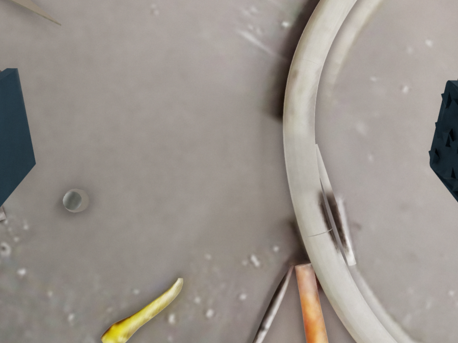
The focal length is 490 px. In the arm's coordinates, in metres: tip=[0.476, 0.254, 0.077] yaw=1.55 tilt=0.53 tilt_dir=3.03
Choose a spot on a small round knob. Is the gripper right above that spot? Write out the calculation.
Small round knob: at (73, 197)
Going straight down, the gripper lands at: (222, 147)
Error right in the picture ~ -0.042 m
Error up in the picture ~ -0.015 m
Picture right, in the arm's axes = (cos(yaw), sin(yaw)) = (cos(1.55), sin(1.55)) = (0.021, 1.000)
Picture up, in the arm's axes = (-sin(yaw), cos(yaw)) = (-1.000, 0.021)
Move = error right * picture right + error up * picture up = -0.042 * (0.021, 1.000) + (-0.015) * (-1.000, 0.021) = (0.014, -0.042) m
Goal = tip + move = (0.476, 0.254) + (0.014, -0.042) = (0.490, 0.212) m
Length of the move = sqrt(0.014**2 + (-0.042)**2) = 0.044 m
Lined up (within 0.02 m)? 0.044 >= 0.02, so no
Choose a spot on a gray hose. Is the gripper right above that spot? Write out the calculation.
Gray hose: at (301, 108)
Going straight down, the gripper lands at: (222, 147)
Error right in the picture ~ 0.021 m
Error up in the picture ~ 0.010 m
Picture right, in the arm's axes = (cos(yaw), sin(yaw)) = (cos(1.55), sin(1.55)) = (0.021, 1.000)
Picture up, in the arm's axes = (-sin(yaw), cos(yaw)) = (-1.000, 0.021)
Move = error right * picture right + error up * picture up = 0.021 * (0.021, 1.000) + 0.010 * (-1.000, 0.021) = (-0.010, 0.021) m
Goal = tip + move = (0.476, 0.254) + (-0.010, 0.021) = (0.466, 0.275) m
Length of the move = sqrt((-0.010)**2 + 0.021**2) = 0.023 m
Lined up (within 0.02 m)? 0.023 >= 0.02, so no
